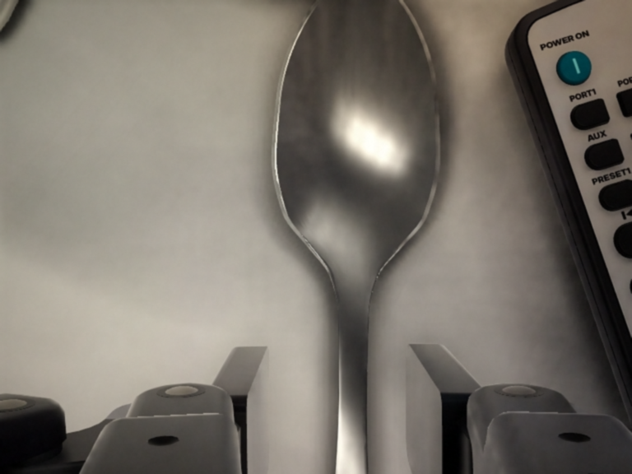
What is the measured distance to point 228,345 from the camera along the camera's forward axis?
17.1 centimetres

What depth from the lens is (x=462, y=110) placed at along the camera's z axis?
0.176 meters

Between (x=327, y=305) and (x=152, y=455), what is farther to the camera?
(x=327, y=305)

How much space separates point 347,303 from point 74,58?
0.285ft

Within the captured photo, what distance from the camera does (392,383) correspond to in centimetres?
17.0

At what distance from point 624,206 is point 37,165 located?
0.426 ft

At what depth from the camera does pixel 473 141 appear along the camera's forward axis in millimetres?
176

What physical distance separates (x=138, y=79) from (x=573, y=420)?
0.141 metres

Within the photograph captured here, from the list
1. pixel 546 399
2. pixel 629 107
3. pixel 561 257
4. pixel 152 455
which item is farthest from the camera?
pixel 561 257

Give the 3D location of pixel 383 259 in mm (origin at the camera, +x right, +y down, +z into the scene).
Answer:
(15, 5, 168)

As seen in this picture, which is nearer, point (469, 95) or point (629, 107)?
point (629, 107)

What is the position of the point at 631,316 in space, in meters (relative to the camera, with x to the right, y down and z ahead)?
(0.063, 0.016, 0.150)

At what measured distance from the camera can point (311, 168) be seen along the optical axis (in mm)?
171

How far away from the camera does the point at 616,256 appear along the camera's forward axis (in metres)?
0.151

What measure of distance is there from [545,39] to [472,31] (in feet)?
0.086

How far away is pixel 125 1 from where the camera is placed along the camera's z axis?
180mm

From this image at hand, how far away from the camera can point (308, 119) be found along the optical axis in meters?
0.169
